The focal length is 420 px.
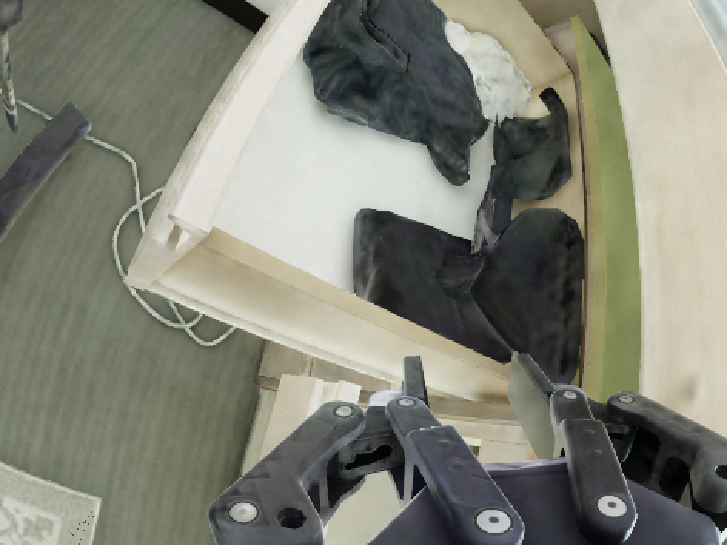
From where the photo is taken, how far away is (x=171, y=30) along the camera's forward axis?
850 mm

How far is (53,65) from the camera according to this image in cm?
65.8

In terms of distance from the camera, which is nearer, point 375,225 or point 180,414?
point 375,225

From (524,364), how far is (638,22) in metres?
0.408

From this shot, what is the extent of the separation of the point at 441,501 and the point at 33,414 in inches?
33.47

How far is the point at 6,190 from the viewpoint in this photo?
0.531 m

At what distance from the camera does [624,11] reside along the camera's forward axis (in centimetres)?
33.0

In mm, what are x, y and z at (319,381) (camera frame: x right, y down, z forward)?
(-37, 91, 340)

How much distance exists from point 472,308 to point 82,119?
75.6 centimetres

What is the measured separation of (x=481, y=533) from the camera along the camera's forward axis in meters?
0.059

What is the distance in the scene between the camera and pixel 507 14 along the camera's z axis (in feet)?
1.863

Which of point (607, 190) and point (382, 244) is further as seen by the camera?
point (607, 190)

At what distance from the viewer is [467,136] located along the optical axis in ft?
1.698

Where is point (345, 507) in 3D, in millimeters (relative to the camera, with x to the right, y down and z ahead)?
(-20, 233, 368)

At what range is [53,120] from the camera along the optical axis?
0.591 m

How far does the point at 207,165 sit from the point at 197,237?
3.1cm

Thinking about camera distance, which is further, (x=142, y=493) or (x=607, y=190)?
(x=142, y=493)
